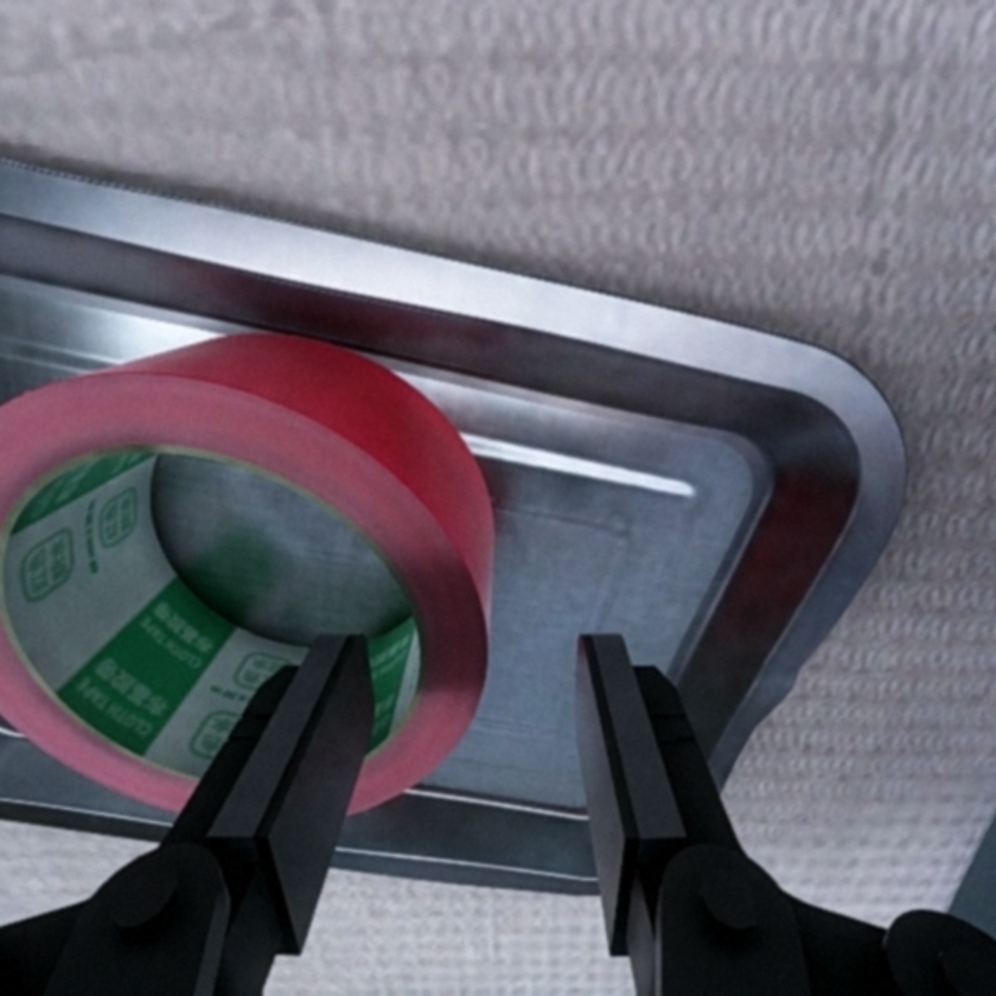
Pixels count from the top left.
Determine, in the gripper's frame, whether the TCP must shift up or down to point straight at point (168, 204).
up
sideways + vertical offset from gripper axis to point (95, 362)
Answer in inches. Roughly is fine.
3 to the left and 2 up
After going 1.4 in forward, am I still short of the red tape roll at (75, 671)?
no
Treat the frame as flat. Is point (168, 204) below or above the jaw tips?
above
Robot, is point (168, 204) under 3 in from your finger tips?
no
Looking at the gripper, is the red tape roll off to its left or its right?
left
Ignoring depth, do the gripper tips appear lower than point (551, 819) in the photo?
no
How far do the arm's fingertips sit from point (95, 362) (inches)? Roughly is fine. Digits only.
4
